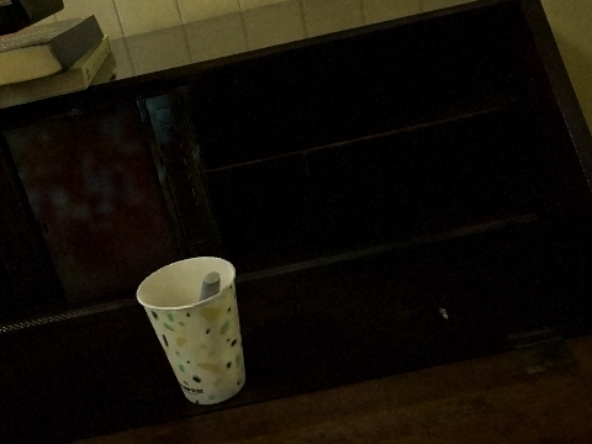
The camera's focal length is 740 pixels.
Operator: For this image, determine the depth of the white patterned coffee cup at <206, 375>. (in centimetres)
Robot: 64.6 cm
Operator: 200 cm — is the surface at <526, 392> closer than that to the camera? Reply YES or NO.
Robot: YES
Operator: How far does the camera sit from the surface at <363, 220> in centimetres?
Robot: 92.6 cm
Operator: Is the surface at <73, 221> more than 60 cm from where the picture was taken? Reply YES or NO.
Robot: YES
Operator: Guess how far the surface at <250, 274> is from the lens. (in centimetres)
Robot: 85.7 cm
Operator: How far is the surface at <558, 265> beyond the surface at <481, 402> as seen from the camera in centimetres?
Robot: 14.8 cm
Operator: How far would I have to move to get from the white patterned coffee cup at <206, 375> to the surface at <526, 392> in a straight line in centimetres?
Robot: 26.9 cm
